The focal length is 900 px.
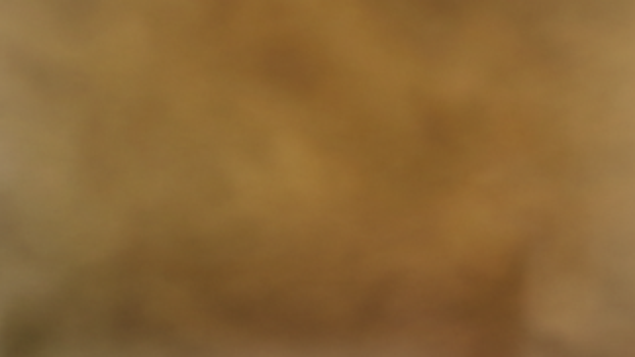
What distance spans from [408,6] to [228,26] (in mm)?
16

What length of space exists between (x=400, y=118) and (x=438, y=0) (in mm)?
11

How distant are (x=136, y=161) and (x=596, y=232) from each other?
4.4cm

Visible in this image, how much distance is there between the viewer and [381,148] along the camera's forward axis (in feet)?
0.276

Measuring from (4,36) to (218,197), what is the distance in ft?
0.080

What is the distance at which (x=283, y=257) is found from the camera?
87mm

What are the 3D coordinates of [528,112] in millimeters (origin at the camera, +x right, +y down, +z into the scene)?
(19, -6, 84)

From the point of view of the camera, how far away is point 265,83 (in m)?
0.081

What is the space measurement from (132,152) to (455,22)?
0.031 metres

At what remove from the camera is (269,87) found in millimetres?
81

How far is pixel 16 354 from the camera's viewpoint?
88 millimetres

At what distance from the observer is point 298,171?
0.276 feet

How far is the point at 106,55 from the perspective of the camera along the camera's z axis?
7.9 centimetres

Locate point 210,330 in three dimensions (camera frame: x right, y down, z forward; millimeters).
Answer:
(-11, 15, 89)

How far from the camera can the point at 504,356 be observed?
0.093 m

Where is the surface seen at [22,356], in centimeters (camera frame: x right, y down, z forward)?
(-3.0, 1.8, 8.8)

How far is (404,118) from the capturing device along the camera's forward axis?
8.3 centimetres
